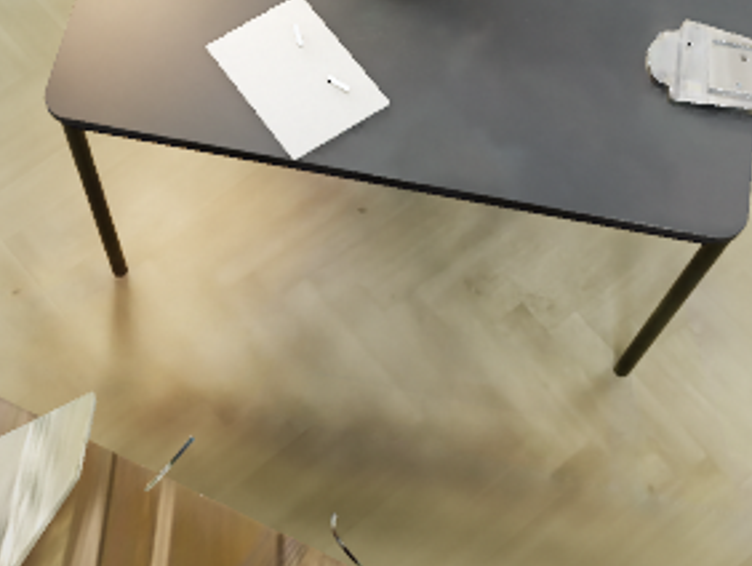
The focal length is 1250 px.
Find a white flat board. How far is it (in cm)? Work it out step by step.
Location: (308, 73)
Opposite edges: (253, 109), (339, 42)
Apparent size = sqrt((339 - 253)^2 + (109 - 42)^2) = 109 px
True size: about 21.4 cm
Depth = focal length * true size / apparent size = 1250 * 21.4 / 109 = 245.4 cm
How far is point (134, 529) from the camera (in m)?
1.945
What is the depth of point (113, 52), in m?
2.368
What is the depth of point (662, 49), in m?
2.328
